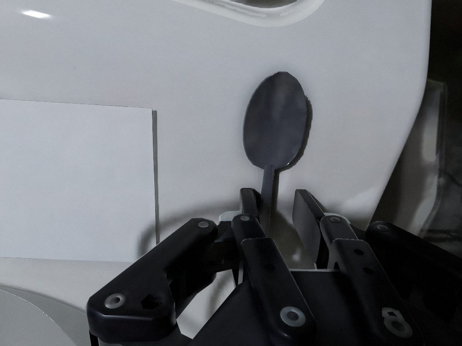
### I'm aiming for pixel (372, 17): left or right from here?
right

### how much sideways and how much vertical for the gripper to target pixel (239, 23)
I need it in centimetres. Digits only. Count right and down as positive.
(-2.1, -9.9)

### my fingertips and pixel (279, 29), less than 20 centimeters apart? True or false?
true

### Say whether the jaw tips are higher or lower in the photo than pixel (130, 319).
higher

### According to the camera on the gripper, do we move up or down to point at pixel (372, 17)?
up

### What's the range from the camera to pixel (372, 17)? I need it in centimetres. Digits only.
15.6

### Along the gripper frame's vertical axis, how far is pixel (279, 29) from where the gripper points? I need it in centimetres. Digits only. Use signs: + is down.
-9.6

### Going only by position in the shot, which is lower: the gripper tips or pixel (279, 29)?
the gripper tips

